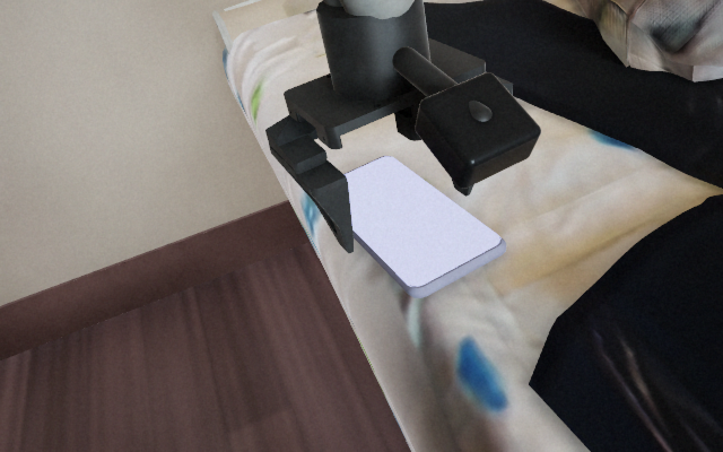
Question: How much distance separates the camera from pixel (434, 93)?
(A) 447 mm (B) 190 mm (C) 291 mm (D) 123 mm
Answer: C

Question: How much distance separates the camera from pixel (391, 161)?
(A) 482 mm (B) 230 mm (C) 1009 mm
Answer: A

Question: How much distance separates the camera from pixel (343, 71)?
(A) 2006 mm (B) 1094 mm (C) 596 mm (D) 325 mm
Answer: D

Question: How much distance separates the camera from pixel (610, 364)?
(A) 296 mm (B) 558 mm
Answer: A

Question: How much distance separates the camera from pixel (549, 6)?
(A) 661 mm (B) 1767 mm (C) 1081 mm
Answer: A

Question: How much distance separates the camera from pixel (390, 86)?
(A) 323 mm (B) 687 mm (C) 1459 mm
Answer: A

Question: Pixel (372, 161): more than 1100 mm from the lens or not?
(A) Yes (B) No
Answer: B

